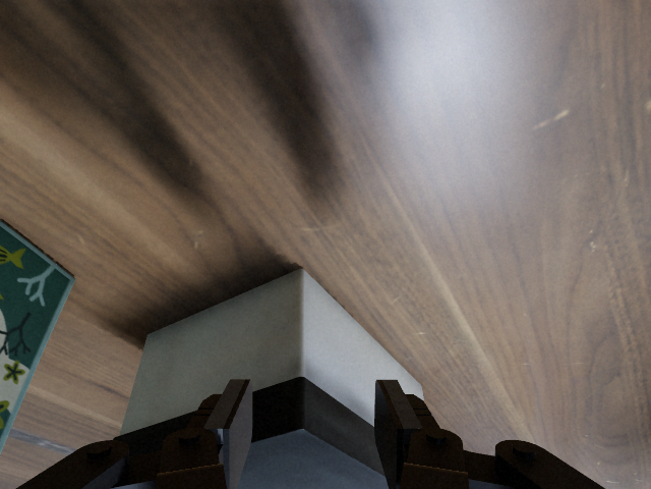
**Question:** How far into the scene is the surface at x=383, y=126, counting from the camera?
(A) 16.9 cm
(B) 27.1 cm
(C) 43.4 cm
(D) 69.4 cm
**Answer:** A

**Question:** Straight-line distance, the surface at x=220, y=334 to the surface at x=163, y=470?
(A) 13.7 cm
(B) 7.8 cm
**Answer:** A

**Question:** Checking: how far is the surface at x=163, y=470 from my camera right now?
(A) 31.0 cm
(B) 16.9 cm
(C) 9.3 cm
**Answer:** C

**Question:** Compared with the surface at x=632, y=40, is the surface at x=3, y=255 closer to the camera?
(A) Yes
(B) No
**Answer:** B

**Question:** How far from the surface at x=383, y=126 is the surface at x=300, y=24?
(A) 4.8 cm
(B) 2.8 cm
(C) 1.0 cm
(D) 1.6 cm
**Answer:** A

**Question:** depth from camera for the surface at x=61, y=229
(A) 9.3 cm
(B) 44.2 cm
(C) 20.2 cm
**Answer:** C

